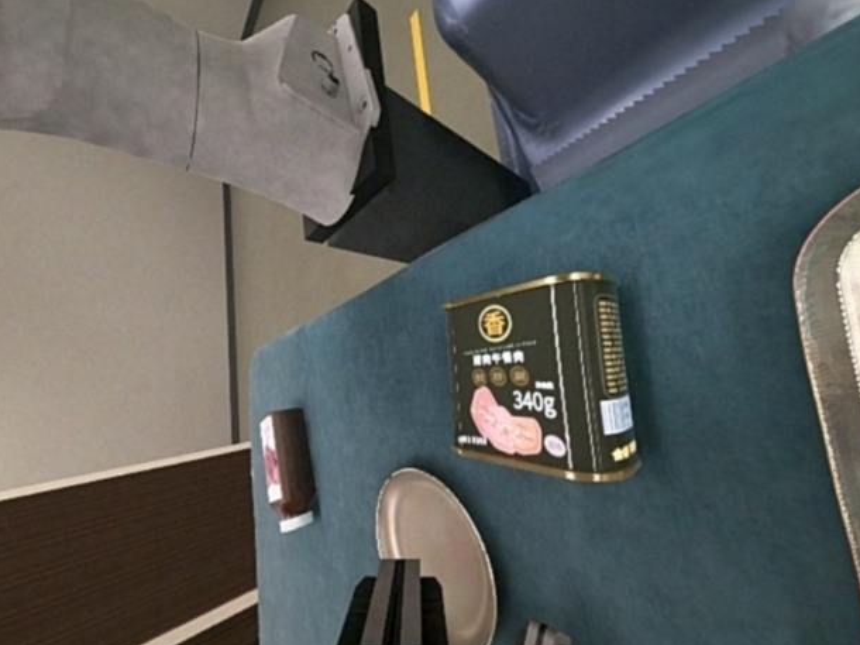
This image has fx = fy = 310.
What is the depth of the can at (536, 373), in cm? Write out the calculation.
Real span ≈ 9.0 cm
Endpoints: (526, 282), (548, 475)
Apparent span = √((548 − 526)² + (475 − 282)²) = 194 px
Depth = focal length × real span ÷ apparent span = 310 × 9.0 ÷ 194 = 14.4 cm
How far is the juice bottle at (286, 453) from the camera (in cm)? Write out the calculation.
Real span ≈ 14.2 cm
Endpoints: (280, 409), (296, 516)
Apparent span = √((296 − 280)² + (516 − 409)²) = 108 px
Depth = focal length × real span ÷ apparent span = 310 × 14.2 ÷ 108 = 40.8 cm
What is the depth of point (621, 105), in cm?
31.2
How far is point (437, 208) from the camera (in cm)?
38.1
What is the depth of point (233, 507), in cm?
110.6
